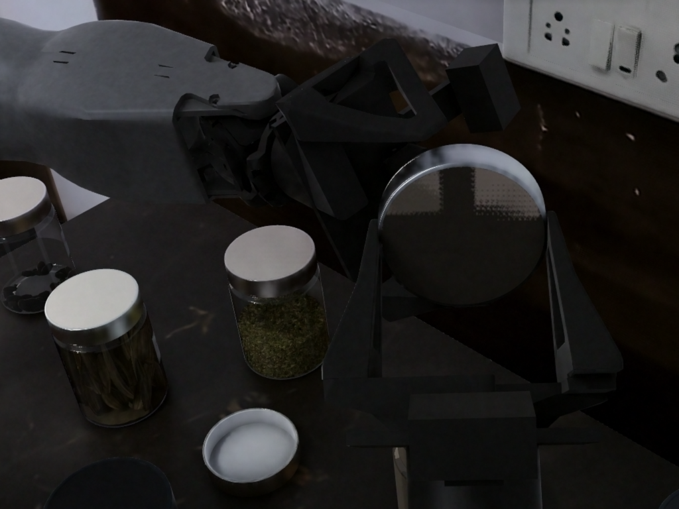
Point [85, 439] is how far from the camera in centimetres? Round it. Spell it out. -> Eighty-two centimetres
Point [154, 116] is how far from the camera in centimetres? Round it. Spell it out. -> Fifty-nine centimetres
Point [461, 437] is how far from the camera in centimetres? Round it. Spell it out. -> Thirty-two centimetres
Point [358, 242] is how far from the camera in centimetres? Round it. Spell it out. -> Fifty-three centimetres
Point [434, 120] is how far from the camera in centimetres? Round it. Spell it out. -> Forty-two centimetres
